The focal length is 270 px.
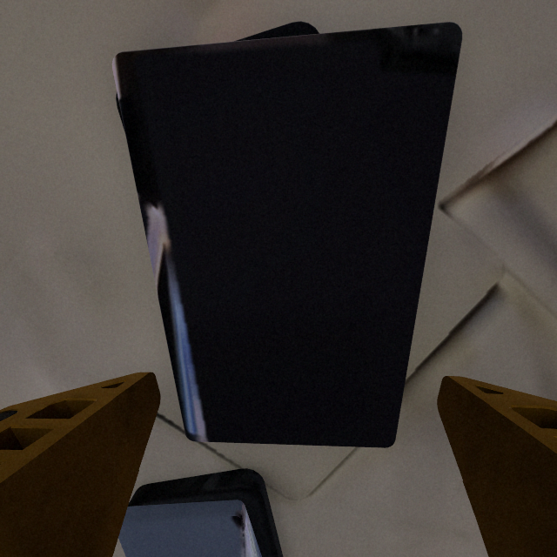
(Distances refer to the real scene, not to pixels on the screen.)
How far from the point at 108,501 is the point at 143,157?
0.094m

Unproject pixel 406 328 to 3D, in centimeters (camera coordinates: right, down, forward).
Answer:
(4.3, 1.7, 9.0)

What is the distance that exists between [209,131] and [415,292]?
0.264 ft

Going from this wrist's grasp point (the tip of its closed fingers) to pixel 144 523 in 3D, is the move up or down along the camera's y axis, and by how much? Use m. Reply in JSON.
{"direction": "down", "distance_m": 0.077}

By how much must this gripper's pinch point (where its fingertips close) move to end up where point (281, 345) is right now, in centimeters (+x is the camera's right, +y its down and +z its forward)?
(-0.5, -1.3, 0.1)

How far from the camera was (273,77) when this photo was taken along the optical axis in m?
0.075

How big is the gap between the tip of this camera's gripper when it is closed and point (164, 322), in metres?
0.050

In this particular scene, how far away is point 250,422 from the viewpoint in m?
0.101

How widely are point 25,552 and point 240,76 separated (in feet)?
0.372

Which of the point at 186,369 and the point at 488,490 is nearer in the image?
the point at 488,490

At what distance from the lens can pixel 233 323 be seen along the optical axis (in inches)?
3.63

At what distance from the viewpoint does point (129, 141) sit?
0.080m

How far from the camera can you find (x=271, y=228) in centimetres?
8.4

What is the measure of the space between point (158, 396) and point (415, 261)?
0.324 ft

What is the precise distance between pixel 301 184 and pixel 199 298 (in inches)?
1.94

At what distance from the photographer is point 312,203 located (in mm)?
82

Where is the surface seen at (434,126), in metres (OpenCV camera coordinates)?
(0.044, -0.043, 0.076)

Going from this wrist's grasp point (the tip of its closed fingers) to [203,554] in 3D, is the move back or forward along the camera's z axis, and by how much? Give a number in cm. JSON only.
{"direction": "forward", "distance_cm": 3.4}

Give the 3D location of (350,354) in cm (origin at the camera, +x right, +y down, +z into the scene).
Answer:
(2.5, 2.6, 9.3)

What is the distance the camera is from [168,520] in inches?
4.88

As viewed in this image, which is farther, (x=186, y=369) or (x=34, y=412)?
(x=186, y=369)

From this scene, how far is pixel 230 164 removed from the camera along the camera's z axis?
0.080m

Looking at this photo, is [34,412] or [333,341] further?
[333,341]

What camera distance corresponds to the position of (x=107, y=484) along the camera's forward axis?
2.70 inches

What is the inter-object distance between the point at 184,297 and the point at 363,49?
89 mm
